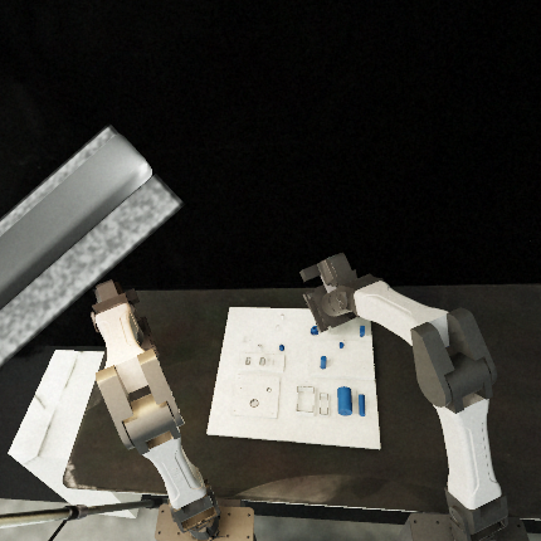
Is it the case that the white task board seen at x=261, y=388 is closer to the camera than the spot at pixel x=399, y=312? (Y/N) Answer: N
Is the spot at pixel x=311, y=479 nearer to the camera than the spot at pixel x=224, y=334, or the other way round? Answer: That's the spot at pixel x=311, y=479.
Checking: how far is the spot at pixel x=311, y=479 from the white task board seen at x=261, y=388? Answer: Just about 23.8 cm.
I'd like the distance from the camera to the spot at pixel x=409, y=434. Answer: Close to 99.3 cm.
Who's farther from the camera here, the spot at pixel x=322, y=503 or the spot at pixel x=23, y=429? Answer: the spot at pixel x=23, y=429
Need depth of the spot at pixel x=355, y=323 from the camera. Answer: The spot at pixel x=355, y=323 sits about 120.7 cm away.
